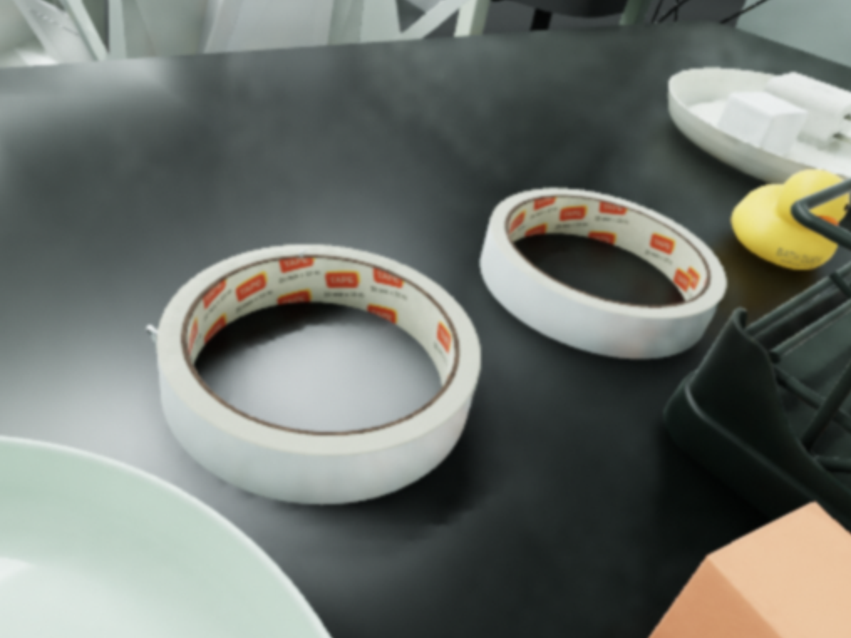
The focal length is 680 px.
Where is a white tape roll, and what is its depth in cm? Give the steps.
Pixel: (188, 317)
Endpoints: (159, 374), (479, 374)
Span in pixels = 479 - 159 = 320 px
Physical span ≈ 8.5 cm
Depth = focal length * physical span / span in pixels = 680 * 8.5 / 320 = 18.1 cm
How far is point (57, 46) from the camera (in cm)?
57.1
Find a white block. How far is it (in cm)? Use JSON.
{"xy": [821, 108], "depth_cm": 42.5}
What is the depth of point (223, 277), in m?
0.208
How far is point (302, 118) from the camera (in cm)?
36.4
